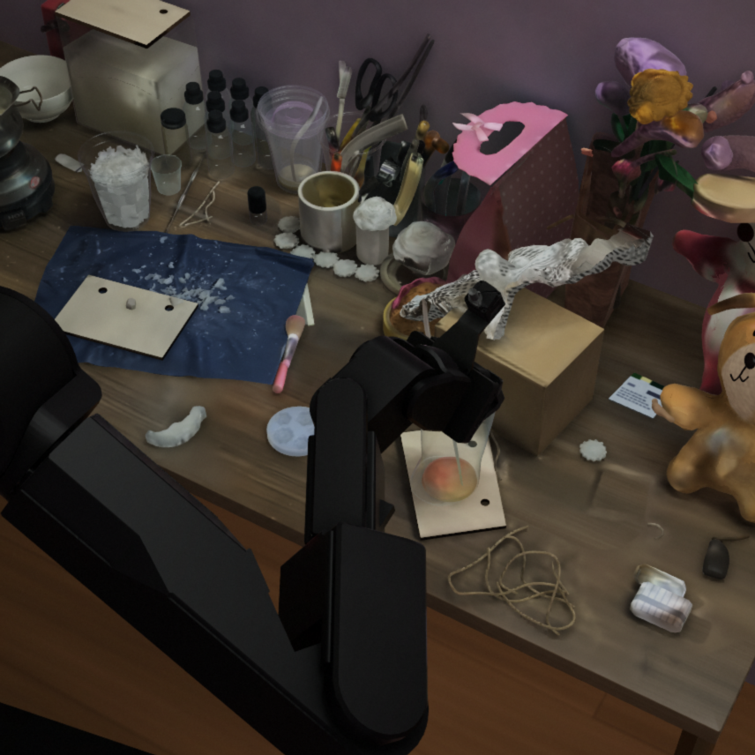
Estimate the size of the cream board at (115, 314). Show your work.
True size ≈ 15.2 cm
Edges: (67, 301), (181, 332)
Apparent size = √((181 - 67)² + (332 - 301)²) = 118 px
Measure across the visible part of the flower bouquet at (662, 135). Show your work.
True size ≈ 17.5 cm
Edges: (639, 210), (684, 67)
Apparent size = √((684 - 639)² + (210 - 67)²) = 150 px
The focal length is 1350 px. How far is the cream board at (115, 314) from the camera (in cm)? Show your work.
Distance = focal length × true size / apparent size = 1350 × 15.2 / 118 = 173.9 cm
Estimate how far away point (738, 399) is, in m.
1.42
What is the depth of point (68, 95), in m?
1.87
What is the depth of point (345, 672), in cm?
96.9
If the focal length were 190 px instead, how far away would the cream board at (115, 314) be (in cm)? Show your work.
Distance = focal length × true size / apparent size = 190 × 15.2 / 118 = 24.5 cm
